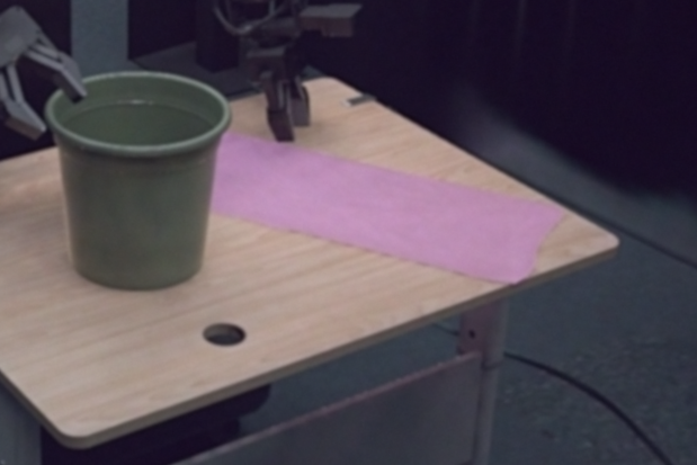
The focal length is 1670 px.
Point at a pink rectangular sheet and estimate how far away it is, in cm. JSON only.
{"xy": [409, 199], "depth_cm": 217.5}
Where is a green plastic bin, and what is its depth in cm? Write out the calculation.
Location: (118, 134)
Edge pixels: (138, 72), (138, 291)
Apparent size = 291 - 72 = 219 px
Physical size: about 27.4 cm
Depth = focal length * physical size / apparent size = 1670 * 27.4 / 219 = 208.9 cm
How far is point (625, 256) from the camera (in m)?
3.309
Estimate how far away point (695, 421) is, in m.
2.807
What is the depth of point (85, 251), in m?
1.971
